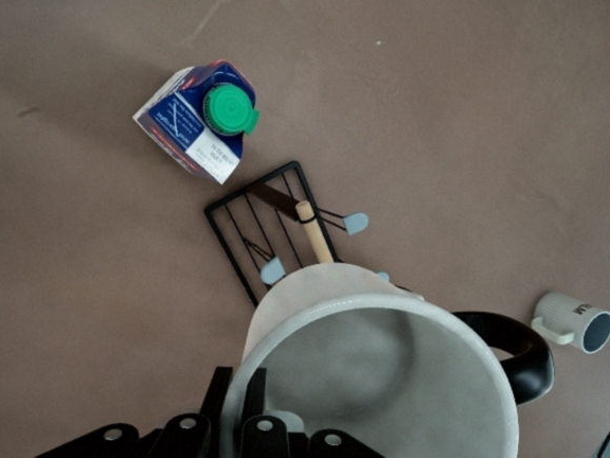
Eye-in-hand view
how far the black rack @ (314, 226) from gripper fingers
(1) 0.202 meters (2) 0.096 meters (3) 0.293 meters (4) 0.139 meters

1

